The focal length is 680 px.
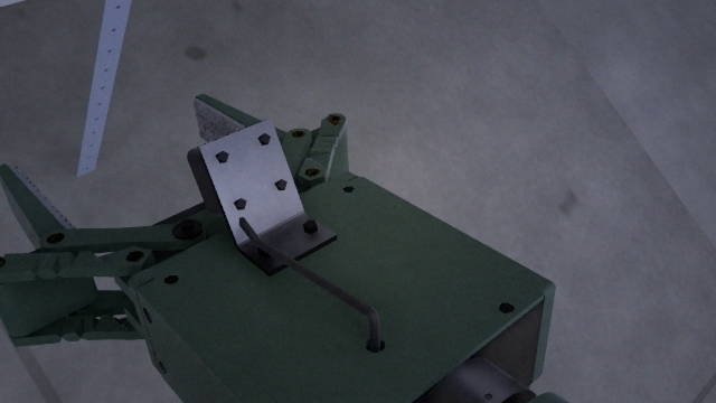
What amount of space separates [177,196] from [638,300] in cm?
90.0

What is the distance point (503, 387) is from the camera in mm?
170

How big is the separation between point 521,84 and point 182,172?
74.5 centimetres

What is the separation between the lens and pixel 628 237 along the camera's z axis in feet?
4.509

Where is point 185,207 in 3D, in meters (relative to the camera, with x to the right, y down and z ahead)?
(-0.257, 0.009, 1.005)

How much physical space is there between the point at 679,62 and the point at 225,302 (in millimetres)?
1739

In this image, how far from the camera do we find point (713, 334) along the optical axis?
4.515 ft

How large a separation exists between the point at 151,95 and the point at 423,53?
1.773 feet

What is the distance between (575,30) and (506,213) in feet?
1.800

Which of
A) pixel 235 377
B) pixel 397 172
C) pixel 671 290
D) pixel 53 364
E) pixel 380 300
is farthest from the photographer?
pixel 671 290

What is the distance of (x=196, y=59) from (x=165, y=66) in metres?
0.054

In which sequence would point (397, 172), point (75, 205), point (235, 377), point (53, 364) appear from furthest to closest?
1. point (397, 172)
2. point (75, 205)
3. point (53, 364)
4. point (235, 377)

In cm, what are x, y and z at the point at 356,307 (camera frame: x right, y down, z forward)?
(0.0, 2.8, 17.8)

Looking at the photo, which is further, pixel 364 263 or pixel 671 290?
pixel 671 290

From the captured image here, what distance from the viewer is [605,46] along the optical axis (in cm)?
157.4

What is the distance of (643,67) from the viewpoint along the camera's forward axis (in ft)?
5.268

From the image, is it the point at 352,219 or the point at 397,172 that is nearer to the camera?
the point at 352,219

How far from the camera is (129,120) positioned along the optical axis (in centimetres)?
101.8

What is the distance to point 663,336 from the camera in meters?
1.317

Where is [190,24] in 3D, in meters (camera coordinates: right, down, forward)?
(-0.278, -0.295, 1.124)

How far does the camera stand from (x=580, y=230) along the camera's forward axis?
1.326 meters

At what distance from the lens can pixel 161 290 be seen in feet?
0.667

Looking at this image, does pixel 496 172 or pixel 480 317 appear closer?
pixel 480 317
